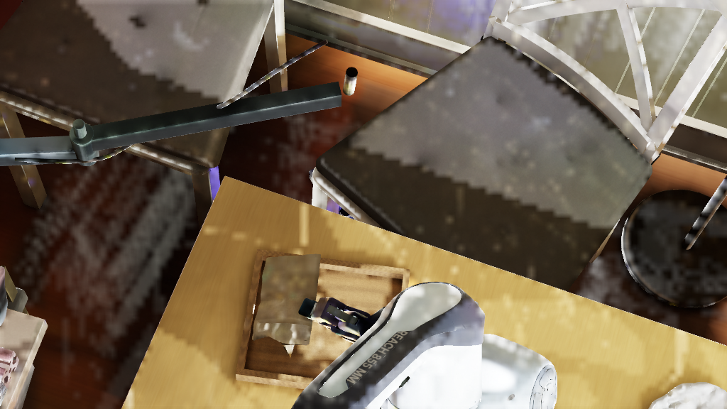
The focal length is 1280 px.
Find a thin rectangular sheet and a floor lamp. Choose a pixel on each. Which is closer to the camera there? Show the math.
Thin rectangular sheet: at (293, 274), depth ≈ 157.0 cm
Floor lamp: at (677, 257), depth ≈ 249.9 cm
Comparison: 157.0 < 249.9
Closer to the camera: thin rectangular sheet
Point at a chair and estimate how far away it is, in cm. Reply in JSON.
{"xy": [526, 144], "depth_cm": 204.6}
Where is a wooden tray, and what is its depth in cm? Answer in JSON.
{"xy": [246, 326], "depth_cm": 161.2}
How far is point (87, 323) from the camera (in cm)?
240.5
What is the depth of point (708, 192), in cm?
259.0
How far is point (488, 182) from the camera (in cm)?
201.4
